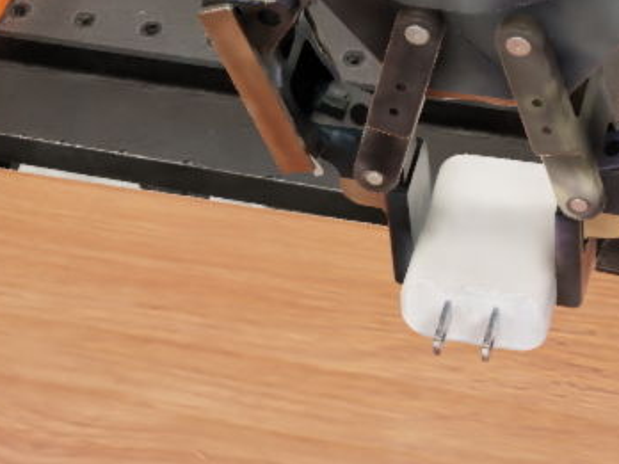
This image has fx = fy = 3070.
Input: depth check: the surface at (554, 292) beyond the surface at (162, 351)?
Output: No.
Input: How far apart, point to point, are the white charger at (465, 239) and the surface at (555, 265)? Give it in cm. Tell me briefly.
Output: 2.5 centimetres or so.
Input: From where this photo was taken, how far away is the white charger at (465, 239)? Give it in cm. Tell me briefly.
Output: 80.6 centimetres, roughly.
Input: Which one is more in the foreground, the surface at (466, 351) or the surface at (468, 73)? Tell me briefly.
Output: The surface at (468, 73) is closer to the camera.
Input: Which lies at a shorter distance from the camera: the surface at (317, 306) or the surface at (555, 265)? Tell me briefly.
Output: Closer: the surface at (555, 265)
Input: In this picture, how far from the camera is the surface at (40, 244)? Give it in cm. Tell me briefly.
Output: 103.1 centimetres or so.
Input: Judging from the image, how far is the surface at (40, 244) from the surface at (554, 292)? Give it in cm. Tell me briefly.
Output: The distance is about 27.4 centimetres.
Input: What distance separates the surface at (468, 73) from the surface at (162, 351)? Give it in cm. Tell me briefly.
Output: My estimate is 26.3 centimetres.
